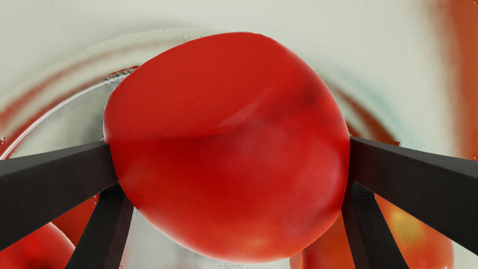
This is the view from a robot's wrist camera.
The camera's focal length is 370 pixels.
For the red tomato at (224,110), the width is 52 millimeters.
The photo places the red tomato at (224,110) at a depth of 74 millimeters.
